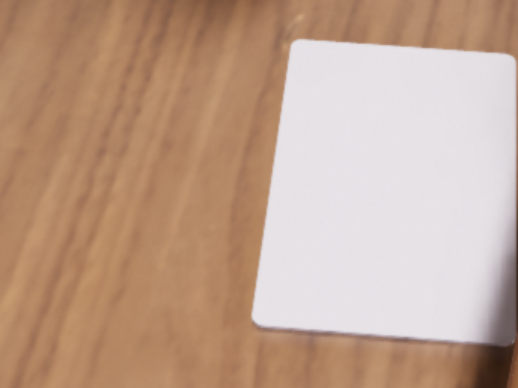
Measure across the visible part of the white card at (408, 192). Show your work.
Actual size ~ 5.4 cm
Opposite edges: (271, 182), (516, 201)
Size in pixels = sqrt((516 - 271)**2 + (201 - 182)**2) = 246 px
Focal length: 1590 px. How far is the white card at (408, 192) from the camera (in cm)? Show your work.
Depth = focal length * actual size / size in pixels = 1590 * 5.4 / 246 = 34.9 cm
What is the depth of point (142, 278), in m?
0.335
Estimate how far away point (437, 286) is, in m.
0.333
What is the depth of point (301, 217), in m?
0.345
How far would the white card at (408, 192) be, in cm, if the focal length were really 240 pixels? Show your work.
Depth = focal length * actual size / size in pixels = 240 * 5.4 / 246 = 5.3 cm
